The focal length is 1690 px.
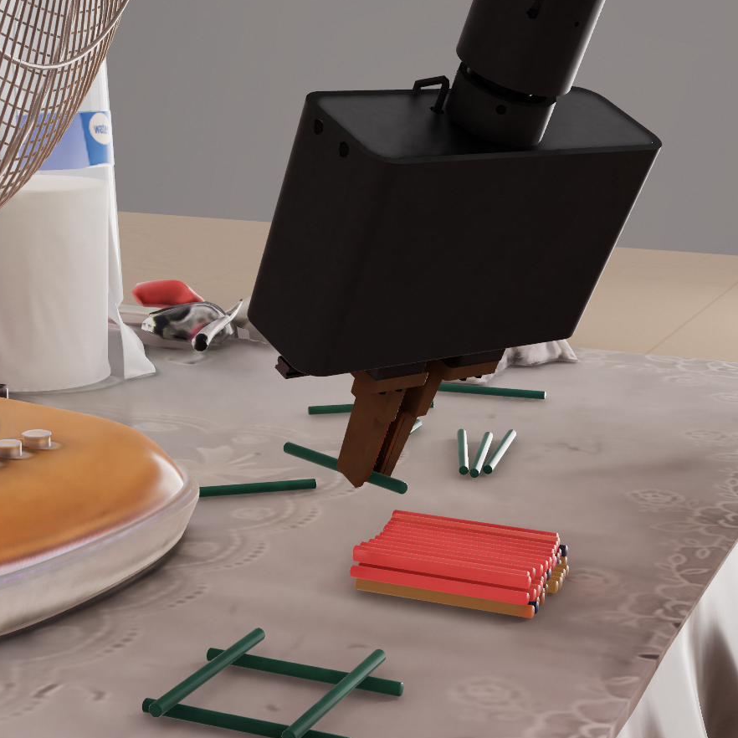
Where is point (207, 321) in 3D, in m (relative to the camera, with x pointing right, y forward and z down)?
(-0.108, 1.131, -0.032)

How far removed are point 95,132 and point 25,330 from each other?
25.1 cm

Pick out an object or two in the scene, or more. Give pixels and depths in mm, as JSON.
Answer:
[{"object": "red stick", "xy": [382, 576], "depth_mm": 676}, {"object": "green stick", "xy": [303, 484], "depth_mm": 819}]

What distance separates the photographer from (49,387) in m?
1.018

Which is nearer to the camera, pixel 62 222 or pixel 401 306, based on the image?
pixel 401 306

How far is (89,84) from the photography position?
77.5 cm

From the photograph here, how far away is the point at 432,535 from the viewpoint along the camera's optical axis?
2.323 ft

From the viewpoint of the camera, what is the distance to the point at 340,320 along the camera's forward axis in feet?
1.884

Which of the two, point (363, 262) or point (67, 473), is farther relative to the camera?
point (67, 473)

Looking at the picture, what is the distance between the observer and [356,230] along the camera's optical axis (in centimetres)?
55.4

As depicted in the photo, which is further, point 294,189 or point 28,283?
point 28,283

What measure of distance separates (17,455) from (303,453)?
11.6 cm

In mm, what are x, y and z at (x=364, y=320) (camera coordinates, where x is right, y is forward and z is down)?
(-2, 581, -17)

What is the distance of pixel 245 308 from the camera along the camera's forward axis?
3.893ft

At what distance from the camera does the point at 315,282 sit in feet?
1.868

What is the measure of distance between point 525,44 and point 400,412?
164 mm

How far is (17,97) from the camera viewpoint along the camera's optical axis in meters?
0.664
